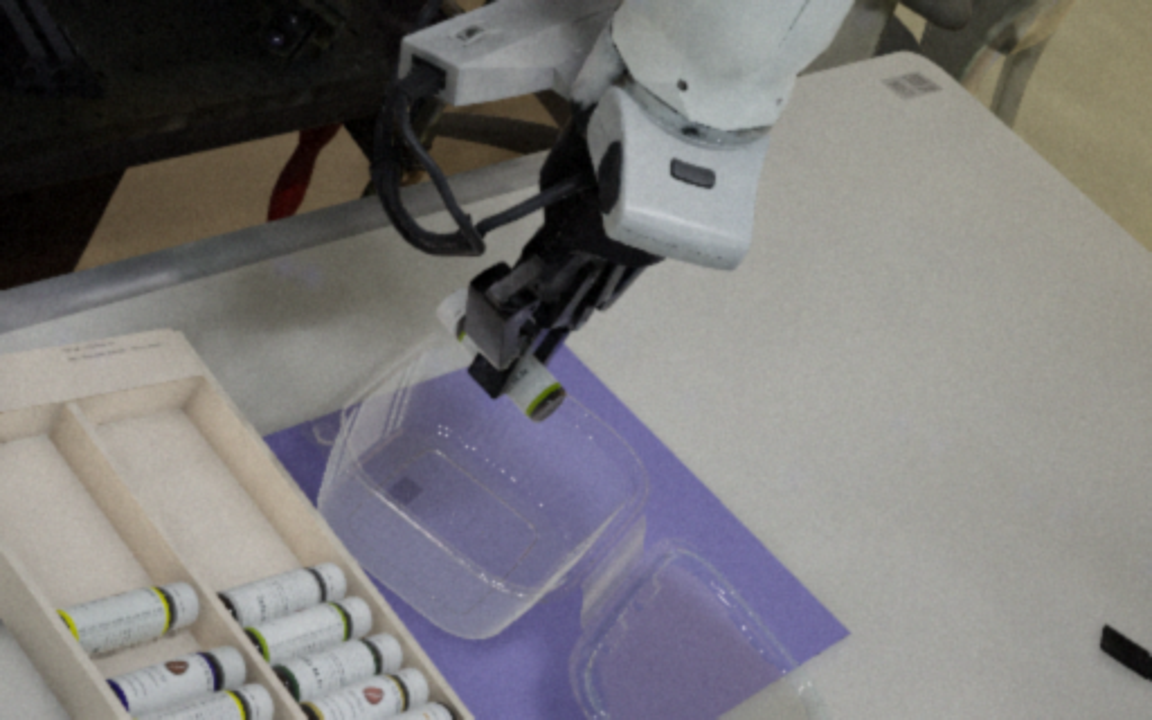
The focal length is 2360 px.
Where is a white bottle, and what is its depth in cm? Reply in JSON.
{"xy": [545, 388], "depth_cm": 119.3}
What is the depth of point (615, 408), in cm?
144.3
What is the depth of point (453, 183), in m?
1.56
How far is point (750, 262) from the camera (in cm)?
167.6
